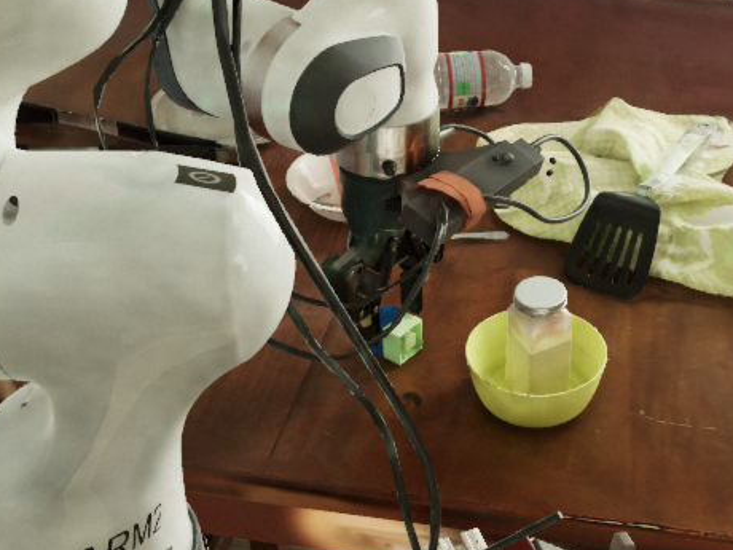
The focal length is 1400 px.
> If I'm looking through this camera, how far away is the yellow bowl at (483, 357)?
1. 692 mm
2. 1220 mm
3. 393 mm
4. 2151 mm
2
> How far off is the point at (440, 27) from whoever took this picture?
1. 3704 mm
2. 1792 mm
2
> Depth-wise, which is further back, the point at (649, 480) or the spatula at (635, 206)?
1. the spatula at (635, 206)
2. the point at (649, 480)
1
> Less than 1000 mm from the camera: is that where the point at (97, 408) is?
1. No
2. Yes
2
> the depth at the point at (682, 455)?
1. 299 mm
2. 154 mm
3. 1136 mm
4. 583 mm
3
